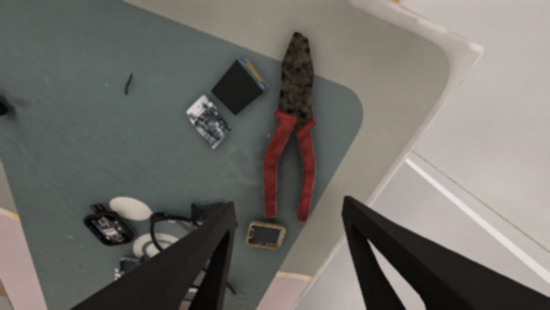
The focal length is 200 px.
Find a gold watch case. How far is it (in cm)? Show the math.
Location: (264, 237)
Edges: (247, 232), (282, 237)
Size in the image = √((282 − 247)² + (237 − 232)²) = 35 px
True size ≈ 4.1 cm
Distance from the camera = focal length × true size / size in the image = 200 × 4.1 / 35 = 23.4 cm
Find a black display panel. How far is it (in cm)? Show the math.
Location: (228, 88)
Edges: (222, 103), (256, 69)
Size in the image = √((256 − 222)² + (103 − 69)²) = 48 px
True size ≈ 3.8 cm
Distance from the camera = focal length × true size / size in the image = 200 × 3.8 / 48 = 15.8 cm
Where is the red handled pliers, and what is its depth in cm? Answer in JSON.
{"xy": [300, 52], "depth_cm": 14.4}
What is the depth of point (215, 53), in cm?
15.4
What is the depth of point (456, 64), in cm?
15.9
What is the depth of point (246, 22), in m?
0.145
